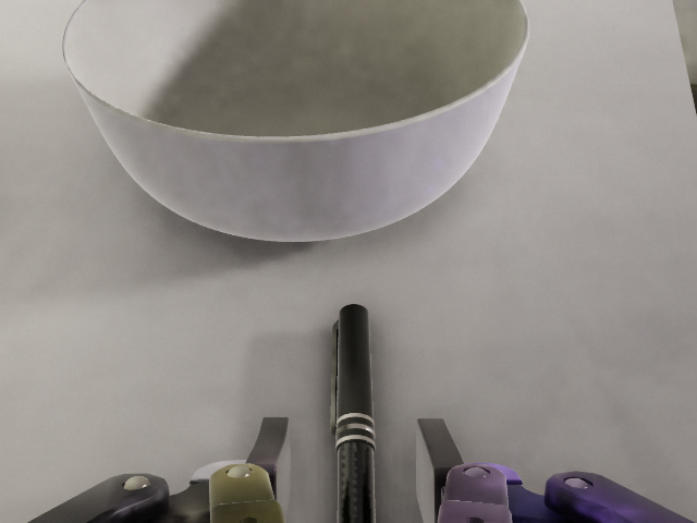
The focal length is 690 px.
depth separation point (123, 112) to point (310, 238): 3.2 cm
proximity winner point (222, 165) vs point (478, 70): point (222, 165)
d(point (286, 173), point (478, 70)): 12.7 cm
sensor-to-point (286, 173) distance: 20.8 cm
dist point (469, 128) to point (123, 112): 10.9 cm
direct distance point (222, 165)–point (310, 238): 4.6 cm
